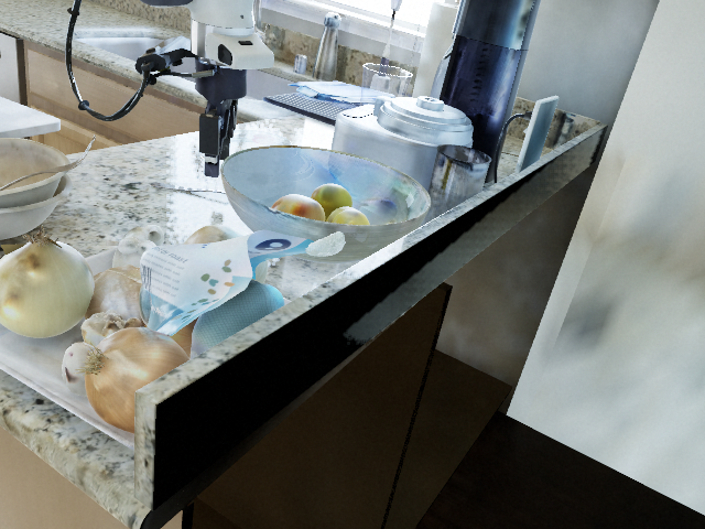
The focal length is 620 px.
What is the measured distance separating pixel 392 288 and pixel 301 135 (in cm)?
77.0

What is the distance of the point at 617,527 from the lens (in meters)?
1.735

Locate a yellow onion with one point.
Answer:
[21, 288]

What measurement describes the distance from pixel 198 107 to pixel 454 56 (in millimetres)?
696

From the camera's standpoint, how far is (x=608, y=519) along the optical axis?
1.756 meters

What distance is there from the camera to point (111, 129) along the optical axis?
1812mm

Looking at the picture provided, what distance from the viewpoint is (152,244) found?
727 mm

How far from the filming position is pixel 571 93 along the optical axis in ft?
5.494

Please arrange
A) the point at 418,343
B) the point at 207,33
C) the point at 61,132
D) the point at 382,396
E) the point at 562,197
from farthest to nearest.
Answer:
the point at 61,132 → the point at 562,197 → the point at 382,396 → the point at 418,343 → the point at 207,33

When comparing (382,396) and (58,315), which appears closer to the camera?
(58,315)

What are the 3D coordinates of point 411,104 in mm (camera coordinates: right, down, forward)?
(106, -287, 1107)

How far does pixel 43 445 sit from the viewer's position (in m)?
0.518

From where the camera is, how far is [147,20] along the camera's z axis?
2.370 metres

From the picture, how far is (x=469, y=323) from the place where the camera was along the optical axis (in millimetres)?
2069

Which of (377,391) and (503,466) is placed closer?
(377,391)

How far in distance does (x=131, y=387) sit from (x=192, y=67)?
6.215ft

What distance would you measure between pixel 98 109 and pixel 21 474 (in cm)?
136.3

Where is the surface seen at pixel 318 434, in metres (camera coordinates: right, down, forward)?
(-0.063, 0.321, 1.174)
